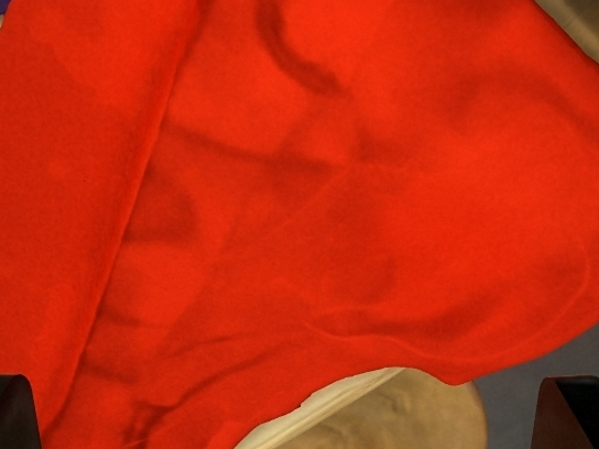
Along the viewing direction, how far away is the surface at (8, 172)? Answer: 30.8 cm
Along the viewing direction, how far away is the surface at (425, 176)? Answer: 27.3 cm
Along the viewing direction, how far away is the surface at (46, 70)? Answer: 28.8 cm
